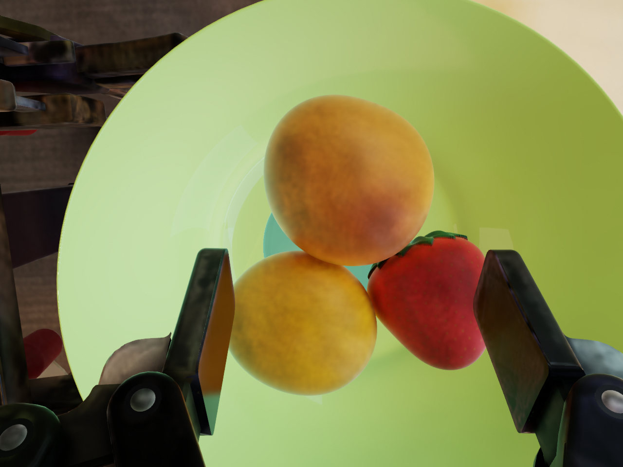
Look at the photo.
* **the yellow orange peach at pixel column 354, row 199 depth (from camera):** 13.8 cm
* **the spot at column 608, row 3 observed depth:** 19.0 cm
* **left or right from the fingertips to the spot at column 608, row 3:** right
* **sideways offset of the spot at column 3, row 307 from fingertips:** 17.4 cm to the left
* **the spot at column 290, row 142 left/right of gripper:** left
